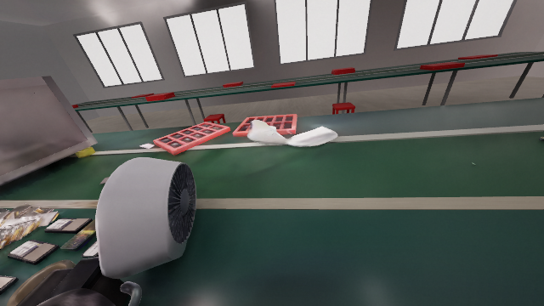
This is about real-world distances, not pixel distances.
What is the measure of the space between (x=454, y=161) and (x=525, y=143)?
0.347m

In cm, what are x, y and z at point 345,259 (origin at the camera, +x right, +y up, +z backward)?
(16.0, -23.2, -35.9)

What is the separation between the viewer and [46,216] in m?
0.576

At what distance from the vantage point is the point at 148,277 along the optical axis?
0.374m

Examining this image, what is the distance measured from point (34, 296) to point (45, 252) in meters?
0.283

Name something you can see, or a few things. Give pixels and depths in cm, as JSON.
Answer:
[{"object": "curved white sheet", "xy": [320, 136], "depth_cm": 88.2}, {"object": "phone assembly", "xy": [33, 250], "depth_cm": 46.4}, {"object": "grey desk fan", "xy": [141, 205], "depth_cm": 30.6}]

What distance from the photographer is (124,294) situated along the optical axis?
0.336m

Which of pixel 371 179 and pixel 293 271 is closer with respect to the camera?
pixel 293 271

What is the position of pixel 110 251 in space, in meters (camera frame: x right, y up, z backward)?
(-0.281, -0.171, -0.287)

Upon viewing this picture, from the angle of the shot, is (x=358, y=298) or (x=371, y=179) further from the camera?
(x=371, y=179)

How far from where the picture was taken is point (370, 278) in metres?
0.324

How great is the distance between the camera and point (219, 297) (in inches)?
12.80

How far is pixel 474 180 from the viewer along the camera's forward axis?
517mm

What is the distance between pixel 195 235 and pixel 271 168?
363 millimetres

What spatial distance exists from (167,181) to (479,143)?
1145 millimetres

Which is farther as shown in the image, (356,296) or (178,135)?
(178,135)

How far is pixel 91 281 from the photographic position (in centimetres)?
29.6

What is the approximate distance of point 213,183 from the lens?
26.13 inches
